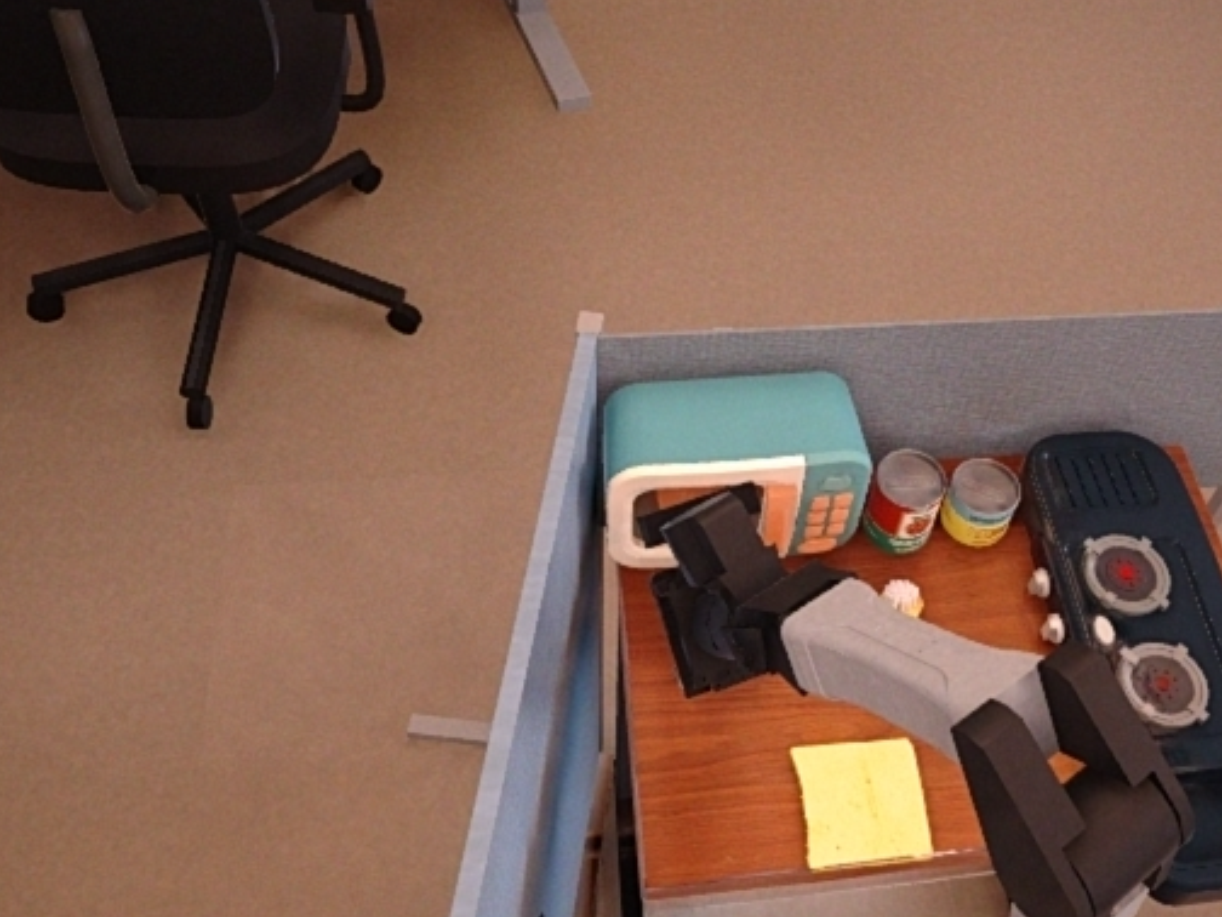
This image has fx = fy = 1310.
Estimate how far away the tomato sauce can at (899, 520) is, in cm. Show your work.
Physical size ≈ 6.3 cm
Edge pixels: (865, 512), (930, 529)
Apparent size = sqrt((930 - 865)^2 + (529 - 512)^2) = 67 px
Depth = focal length * physical size / apparent size = 1310 * 6.3 / 67 = 123.2 cm
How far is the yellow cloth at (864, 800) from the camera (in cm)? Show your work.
Physical size ≈ 10.2 cm
Edge pixels: (805, 810), (923, 791)
Apparent size = sqrt((923 - 805)^2 + (810 - 791)^2) = 120 px
Depth = focal length * physical size / apparent size = 1310 * 10.2 / 120 = 111.3 cm
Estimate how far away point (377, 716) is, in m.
1.851
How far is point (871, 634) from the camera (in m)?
0.777
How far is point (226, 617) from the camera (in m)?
1.921
